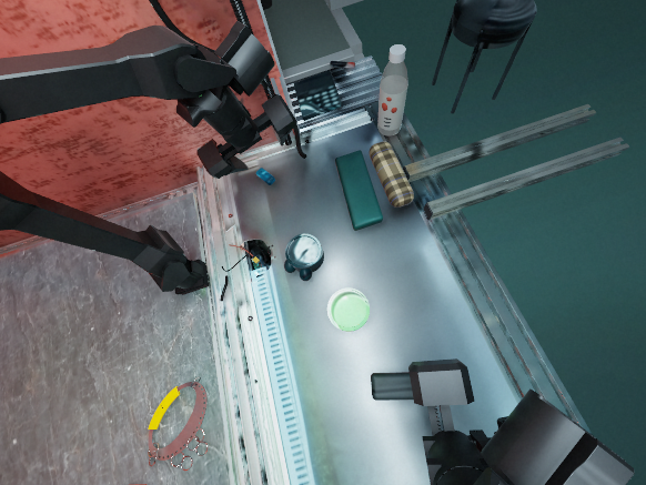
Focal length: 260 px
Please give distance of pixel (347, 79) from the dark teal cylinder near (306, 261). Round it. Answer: About 59 cm.
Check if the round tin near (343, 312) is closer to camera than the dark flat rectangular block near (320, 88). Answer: yes
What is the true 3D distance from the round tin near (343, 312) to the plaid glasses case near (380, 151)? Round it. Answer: About 38 cm, straight-line.
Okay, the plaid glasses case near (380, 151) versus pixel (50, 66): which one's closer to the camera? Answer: It looks like pixel (50, 66) is nearer.
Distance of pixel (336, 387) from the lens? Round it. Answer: Close to 47 cm.
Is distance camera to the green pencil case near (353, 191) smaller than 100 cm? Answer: yes
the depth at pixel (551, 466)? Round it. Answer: About 15 cm from the camera.
